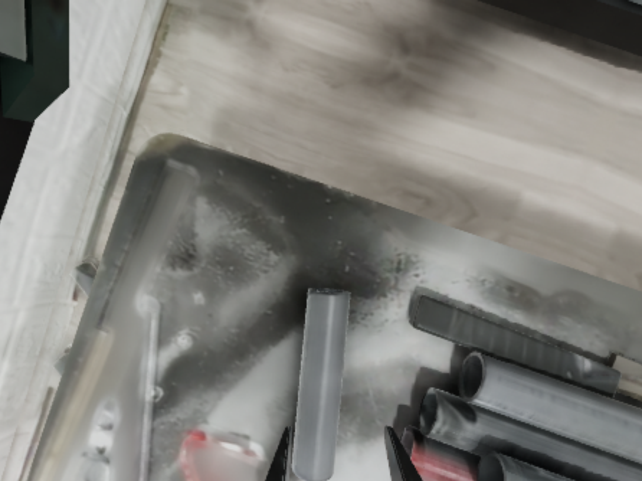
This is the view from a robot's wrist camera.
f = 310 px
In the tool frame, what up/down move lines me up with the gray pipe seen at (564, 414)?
Down 19 millimeters
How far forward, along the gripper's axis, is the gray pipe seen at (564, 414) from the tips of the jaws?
Around 22 millimeters
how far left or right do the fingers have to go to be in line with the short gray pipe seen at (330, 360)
Left 1 millimeter
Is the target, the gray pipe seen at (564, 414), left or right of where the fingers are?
Right
